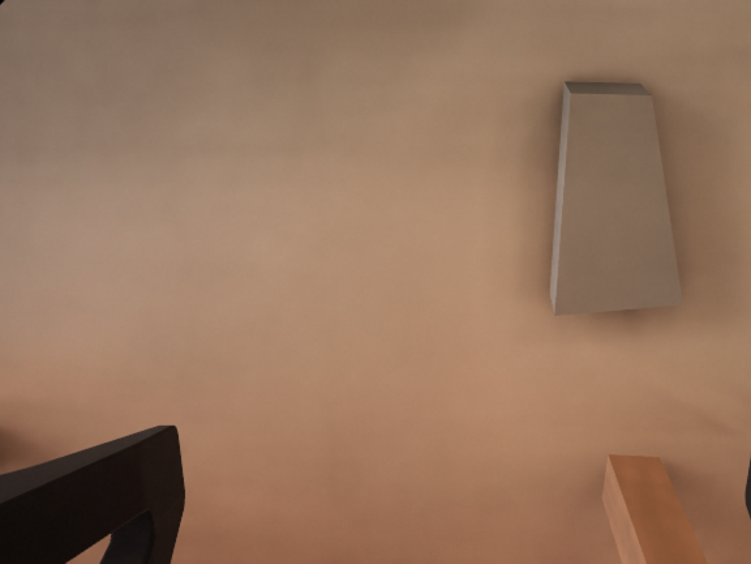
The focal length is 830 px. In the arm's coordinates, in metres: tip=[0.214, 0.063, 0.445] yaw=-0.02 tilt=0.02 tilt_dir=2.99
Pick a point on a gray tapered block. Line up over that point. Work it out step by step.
Gray tapered block: at (606, 227)
Where the gripper would land: (446, 89)
Gap right in the image ~ 0.106 m
Gap up in the image ~ -0.083 m
Image right, in the arm's axes = (cos(yaw), sin(yaw)) = (cos(-0.02), sin(-0.02)) = (1.000, -0.020)
Image up, in the arm's axes = (-sin(yaw), cos(yaw)) = (0.020, 1.000)
Move = gap right * image right + gap up * image up = 0.106 * (1.000, -0.020) + (-0.083) * (0.020, 1.000) = (0.104, -0.085) m
Goal = tip + move = (0.214, 0.063) + (0.104, -0.085) = (0.318, -0.022) m
Distance to move = sqrt(0.104**2 + (-0.085)**2) = 0.134 m
Lined up before moving (within 0.02 m)? 0.134 >= 0.02, so no
